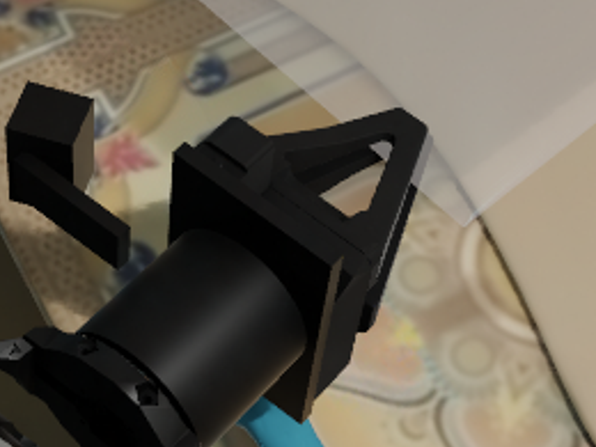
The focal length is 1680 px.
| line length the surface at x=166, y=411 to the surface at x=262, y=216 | 0.067 meters |
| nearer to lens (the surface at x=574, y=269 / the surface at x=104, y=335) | the surface at x=104, y=335 |
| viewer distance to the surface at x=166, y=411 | 0.515 meters |
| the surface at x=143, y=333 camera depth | 0.526 meters |
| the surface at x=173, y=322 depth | 0.529 meters |
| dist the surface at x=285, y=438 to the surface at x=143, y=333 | 0.134 meters |
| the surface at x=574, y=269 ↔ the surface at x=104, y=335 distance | 0.258 meters |
